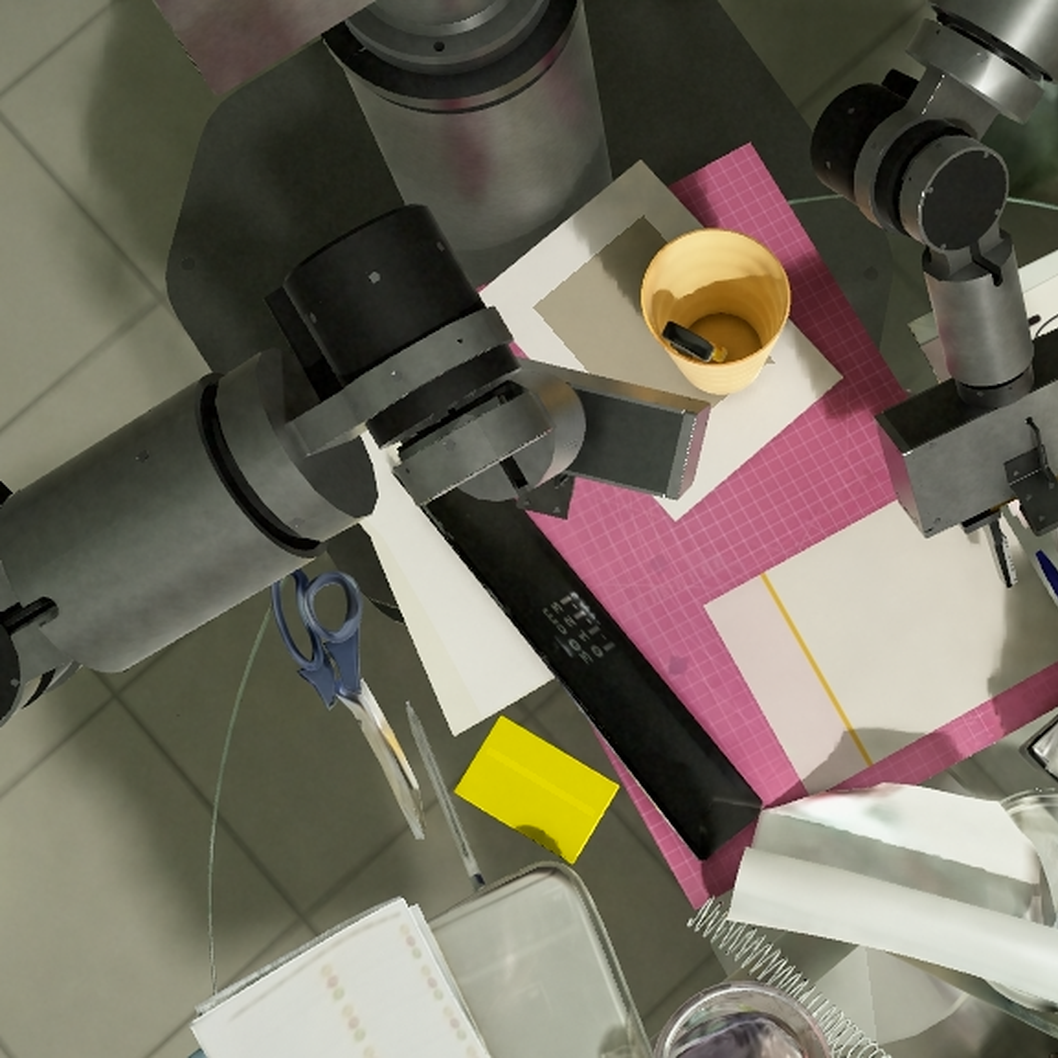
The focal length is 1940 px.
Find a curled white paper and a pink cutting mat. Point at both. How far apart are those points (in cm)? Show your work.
Curled white paper: at (877, 862), depth ~ 127.6 cm
Pink cutting mat: at (614, 548), depth ~ 132.6 cm
Offset in the image plane ~ 27.1 cm
Depth offset = 132.6 - 127.6 = 5.0 cm
Total distance = sqrt(offset in the image plane**2 + depth offset**2) = sqrt(27.1**2 + 5.0**2) = 27.6 cm
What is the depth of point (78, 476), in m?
0.777
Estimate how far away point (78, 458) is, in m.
0.790
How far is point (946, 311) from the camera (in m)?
1.099
